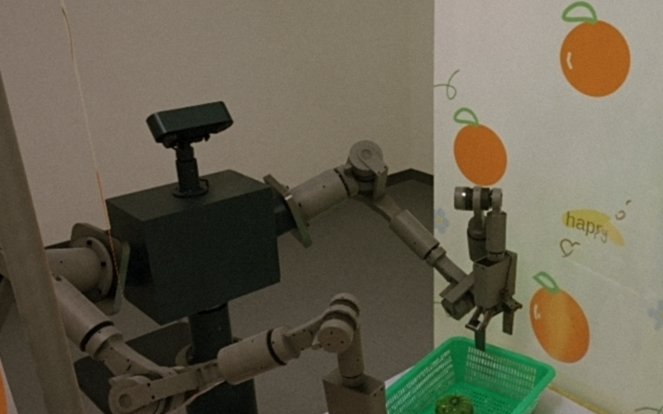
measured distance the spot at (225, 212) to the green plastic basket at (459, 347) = 0.60 m
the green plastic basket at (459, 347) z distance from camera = 1.64 m
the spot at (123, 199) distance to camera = 1.50 m
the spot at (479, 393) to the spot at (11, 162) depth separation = 1.16 m
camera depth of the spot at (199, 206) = 1.44 m
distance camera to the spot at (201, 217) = 1.45 m
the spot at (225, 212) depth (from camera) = 1.48 m
